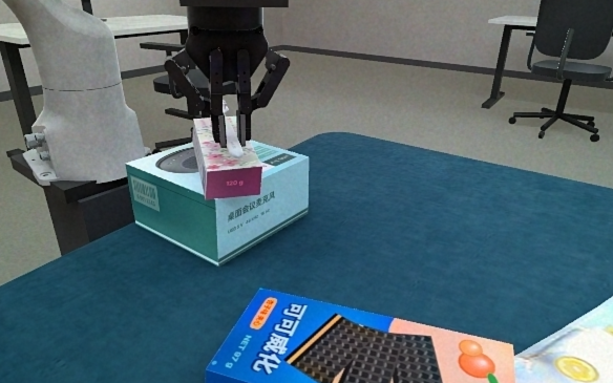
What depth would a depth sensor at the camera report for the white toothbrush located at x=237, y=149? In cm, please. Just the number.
46.9
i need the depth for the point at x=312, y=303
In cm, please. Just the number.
38.5
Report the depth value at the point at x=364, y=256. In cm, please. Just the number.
54.3
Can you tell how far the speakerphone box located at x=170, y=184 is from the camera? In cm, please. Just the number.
52.0
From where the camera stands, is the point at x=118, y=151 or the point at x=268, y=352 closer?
point at x=268, y=352
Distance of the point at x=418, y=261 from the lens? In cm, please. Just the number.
53.4
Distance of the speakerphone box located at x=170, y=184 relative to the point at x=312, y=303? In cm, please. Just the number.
23.8
